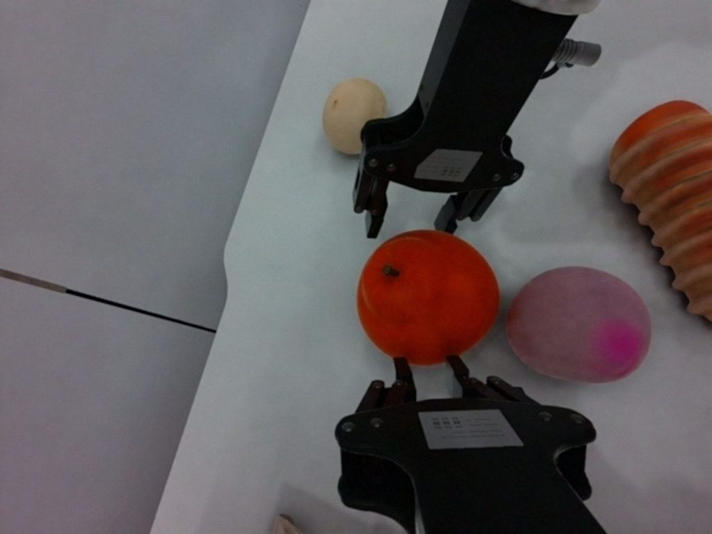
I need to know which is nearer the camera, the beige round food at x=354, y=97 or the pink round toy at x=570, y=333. the pink round toy
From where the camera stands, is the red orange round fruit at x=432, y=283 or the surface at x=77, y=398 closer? the red orange round fruit at x=432, y=283
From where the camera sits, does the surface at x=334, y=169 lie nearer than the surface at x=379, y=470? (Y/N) N
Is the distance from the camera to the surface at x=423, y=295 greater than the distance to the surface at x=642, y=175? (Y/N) N
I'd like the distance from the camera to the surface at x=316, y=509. 23.2 centimetres
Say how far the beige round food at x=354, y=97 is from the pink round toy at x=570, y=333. 22.9 centimetres
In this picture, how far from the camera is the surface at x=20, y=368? 20.6 centimetres
